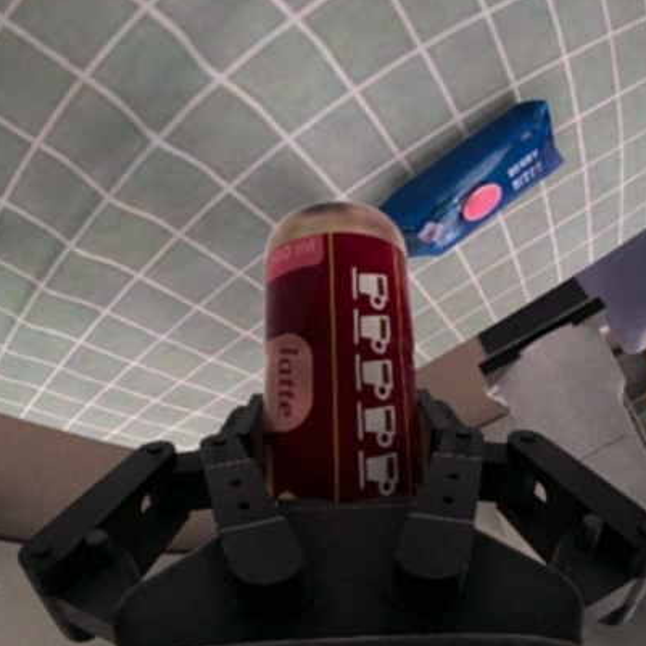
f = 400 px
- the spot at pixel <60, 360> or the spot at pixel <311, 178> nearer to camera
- The spot at pixel <311, 178>
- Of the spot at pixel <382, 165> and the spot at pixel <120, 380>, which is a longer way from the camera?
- The spot at pixel <120, 380>
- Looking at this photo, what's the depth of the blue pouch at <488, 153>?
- Around 17.6 centimeters
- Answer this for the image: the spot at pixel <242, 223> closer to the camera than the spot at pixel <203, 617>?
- Nope
